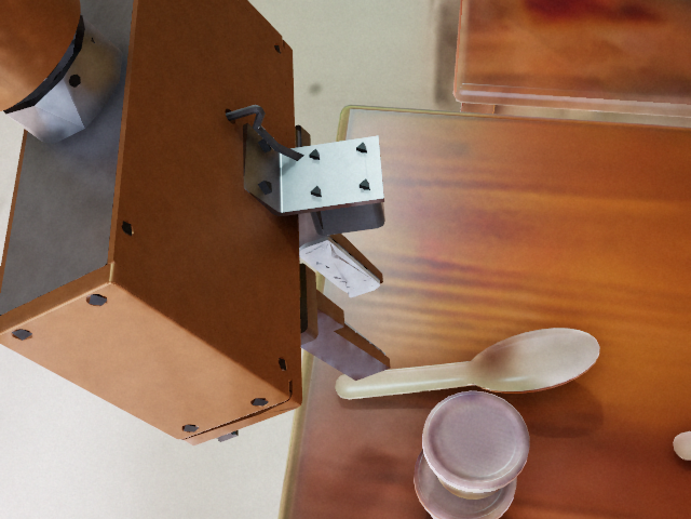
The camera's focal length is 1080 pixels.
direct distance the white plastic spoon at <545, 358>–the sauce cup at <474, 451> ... 86 millimeters
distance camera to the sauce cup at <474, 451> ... 414 millimeters
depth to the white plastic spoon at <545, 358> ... 484 millimeters
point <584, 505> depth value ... 452 millimeters
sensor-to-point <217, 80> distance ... 353 millimeters
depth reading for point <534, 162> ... 556 millimeters
